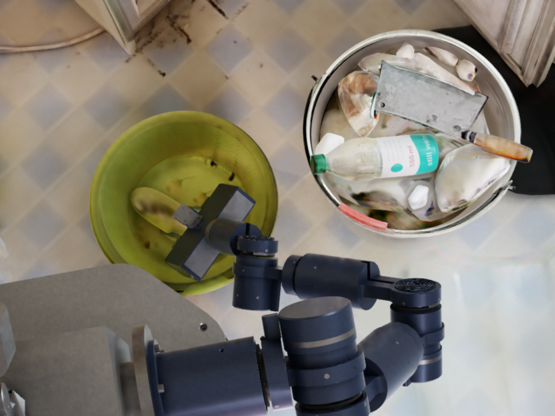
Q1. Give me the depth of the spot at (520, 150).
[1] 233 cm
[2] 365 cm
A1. 1

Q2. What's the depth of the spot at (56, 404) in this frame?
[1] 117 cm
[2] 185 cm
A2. 2

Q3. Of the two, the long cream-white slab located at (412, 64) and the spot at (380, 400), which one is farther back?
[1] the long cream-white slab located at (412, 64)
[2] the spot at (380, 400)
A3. 1

